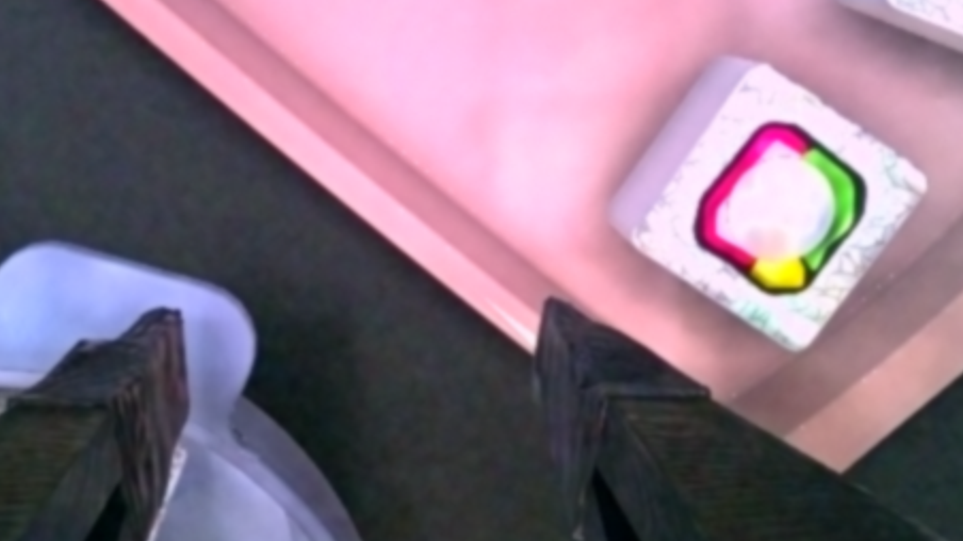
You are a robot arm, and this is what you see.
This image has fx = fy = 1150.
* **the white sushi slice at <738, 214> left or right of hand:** Right
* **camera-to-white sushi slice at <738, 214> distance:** 7.6 inches
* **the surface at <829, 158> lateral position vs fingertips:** 3.1 inches to the right
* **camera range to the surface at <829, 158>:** 7.5 inches
